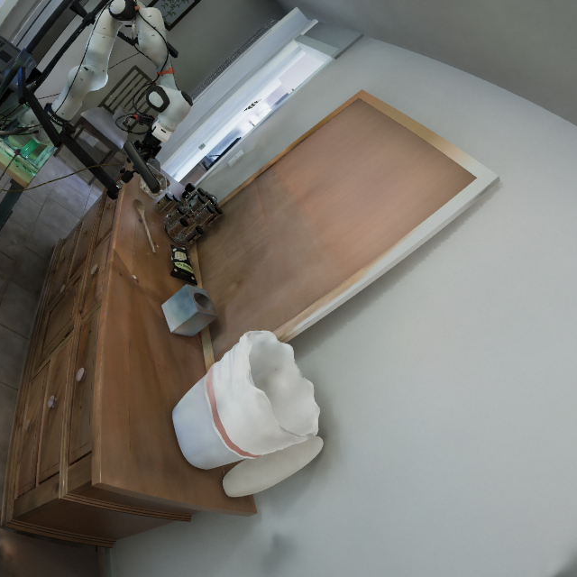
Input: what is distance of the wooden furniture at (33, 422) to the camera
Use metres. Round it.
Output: 1.16
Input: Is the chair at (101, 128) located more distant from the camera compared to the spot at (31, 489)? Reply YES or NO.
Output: YES
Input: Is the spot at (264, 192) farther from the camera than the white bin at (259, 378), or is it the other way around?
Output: spot at (264, 192)
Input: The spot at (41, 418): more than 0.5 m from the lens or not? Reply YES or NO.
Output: YES
